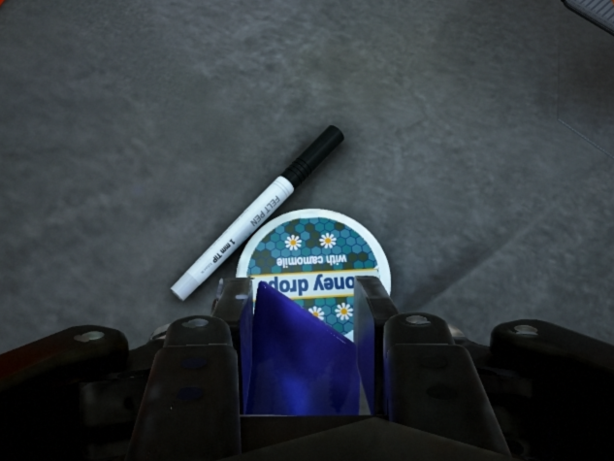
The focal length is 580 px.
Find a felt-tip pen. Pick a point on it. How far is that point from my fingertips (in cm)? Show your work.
Where the fingertips would meet: pixel (304, 316), depth ~ 15.6 cm
Felt-tip pen: pixel (260, 204), depth ~ 32.1 cm
Forward = object depth - fingertip depth = 32.1 - 15.6 = 16.5 cm
Right of the fingertips ~ -2.1 cm
Down from the fingertips ~ -2.8 cm
Straight-line distance = sqrt(forward**2 + right**2 + down**2) = sqrt(16.5**2 + (-2.1)**2 + (-2.8)**2) = 16.9 cm
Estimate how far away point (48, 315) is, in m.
0.31
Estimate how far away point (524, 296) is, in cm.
30.1
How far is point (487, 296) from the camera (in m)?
0.29
